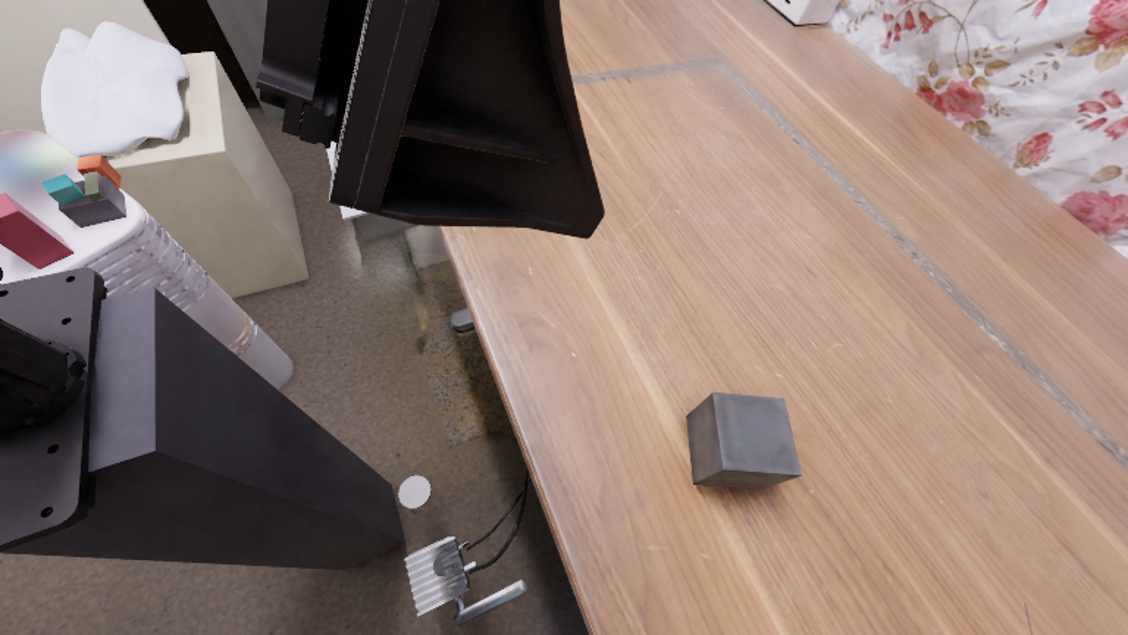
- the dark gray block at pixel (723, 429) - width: 7 cm
